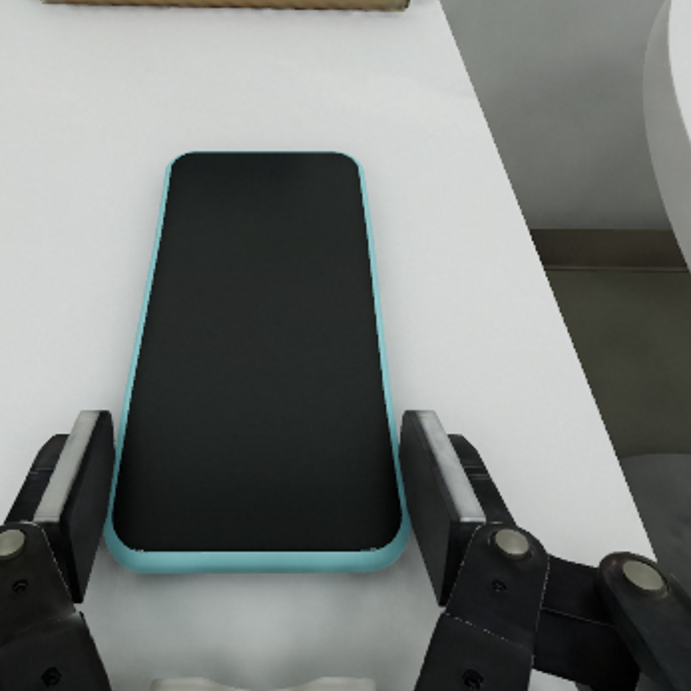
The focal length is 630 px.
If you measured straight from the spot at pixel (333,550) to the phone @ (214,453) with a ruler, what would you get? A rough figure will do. That's roughly 4 centimetres.
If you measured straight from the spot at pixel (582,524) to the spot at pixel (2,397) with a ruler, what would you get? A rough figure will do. That's roughly 15 centimetres.
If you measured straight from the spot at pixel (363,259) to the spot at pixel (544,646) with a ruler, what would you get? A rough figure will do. That's roughly 11 centimetres.
